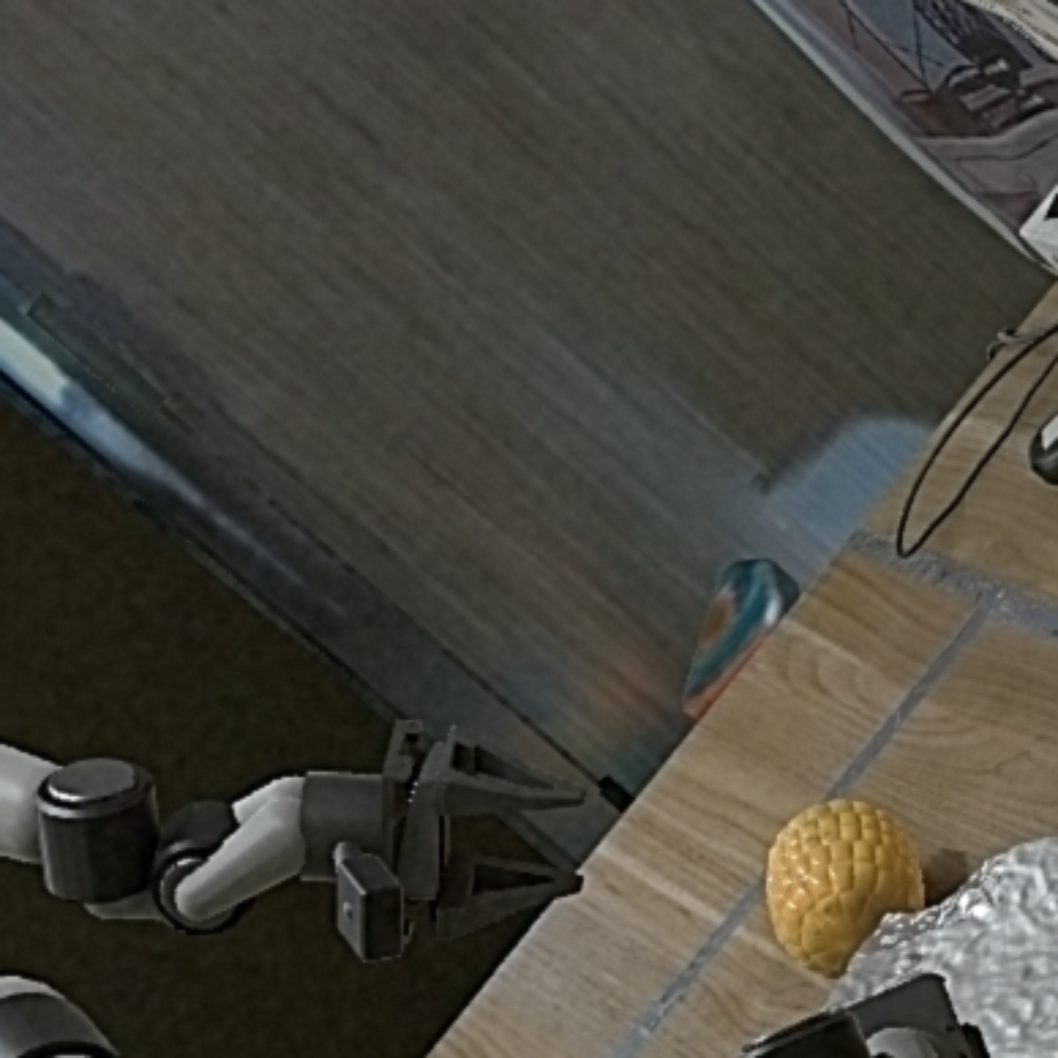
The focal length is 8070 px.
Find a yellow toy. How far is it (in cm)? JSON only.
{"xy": [860, 876], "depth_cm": 444.9}
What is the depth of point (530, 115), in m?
6.039
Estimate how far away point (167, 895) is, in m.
4.243
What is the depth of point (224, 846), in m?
4.227
